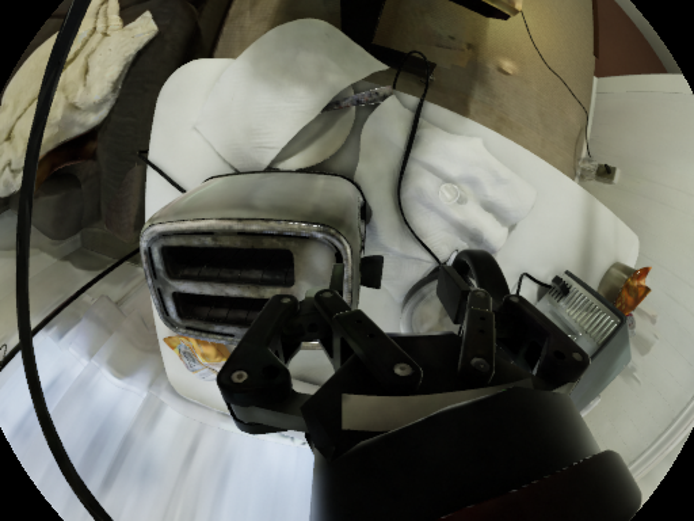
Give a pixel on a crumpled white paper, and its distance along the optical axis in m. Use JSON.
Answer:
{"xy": [487, 216], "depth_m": 0.363}

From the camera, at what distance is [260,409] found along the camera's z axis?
7.0 cm

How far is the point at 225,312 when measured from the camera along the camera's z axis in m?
0.26

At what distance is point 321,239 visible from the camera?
0.21m

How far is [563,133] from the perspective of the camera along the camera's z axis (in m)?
0.96

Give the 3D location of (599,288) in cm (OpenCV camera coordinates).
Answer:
(63.8, 7.0, 44.9)

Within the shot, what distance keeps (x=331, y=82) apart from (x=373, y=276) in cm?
24.8

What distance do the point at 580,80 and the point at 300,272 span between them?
1796 mm

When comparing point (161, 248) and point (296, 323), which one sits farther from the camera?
point (161, 248)

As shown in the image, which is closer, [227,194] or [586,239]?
[227,194]

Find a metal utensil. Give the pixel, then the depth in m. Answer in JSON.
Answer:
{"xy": [369, 97], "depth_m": 0.301}

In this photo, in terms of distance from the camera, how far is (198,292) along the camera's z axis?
226 millimetres

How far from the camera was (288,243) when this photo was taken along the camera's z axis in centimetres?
21.2

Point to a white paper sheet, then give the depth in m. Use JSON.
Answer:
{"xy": [273, 86], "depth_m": 0.290}

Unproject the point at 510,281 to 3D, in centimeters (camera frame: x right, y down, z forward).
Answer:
(31.4, 4.0, 44.2)

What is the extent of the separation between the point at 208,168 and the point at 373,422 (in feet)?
1.34

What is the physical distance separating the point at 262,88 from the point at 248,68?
40 millimetres

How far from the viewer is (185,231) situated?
0.20 meters

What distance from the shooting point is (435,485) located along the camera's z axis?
27 millimetres

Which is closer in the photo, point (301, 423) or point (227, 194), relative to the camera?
point (301, 423)
